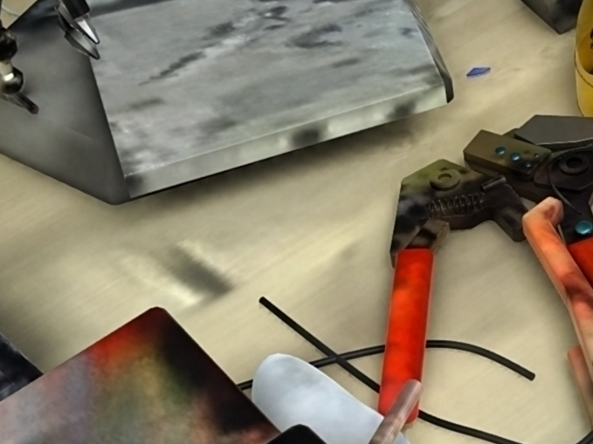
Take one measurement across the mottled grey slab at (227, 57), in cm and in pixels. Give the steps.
True size ≈ 14.1 cm
Endpoints: (100, 95), (408, 4)
Size in the image = √((408 − 100)² + (95 − 4)²) = 321 px
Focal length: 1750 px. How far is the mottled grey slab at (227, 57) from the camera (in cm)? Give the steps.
Distance from the camera = focal length × true size / size in the image = 1750 × 14.1 / 321 = 76.9 cm
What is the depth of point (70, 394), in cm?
48.9
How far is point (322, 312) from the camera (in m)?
0.697
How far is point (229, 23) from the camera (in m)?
0.781
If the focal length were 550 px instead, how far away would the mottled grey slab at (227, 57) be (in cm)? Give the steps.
Distance from the camera = focal length × true size / size in the image = 550 × 14.1 / 321 = 24.2 cm
